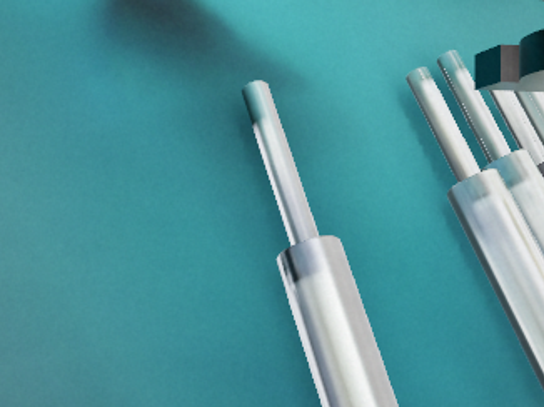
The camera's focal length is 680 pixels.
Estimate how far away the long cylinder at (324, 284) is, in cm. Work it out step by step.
Physical span ≈ 1.5 cm
Endpoints: (288, 297), (351, 275)
Span in the image = √((351 - 288)² + (297 - 275)²) = 67 px
Distance = focal length · physical span / span in the image = 680 · 1.5 / 67 = 15.2 cm
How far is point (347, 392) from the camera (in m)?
0.14
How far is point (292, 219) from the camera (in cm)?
15.8
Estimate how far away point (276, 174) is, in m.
0.16
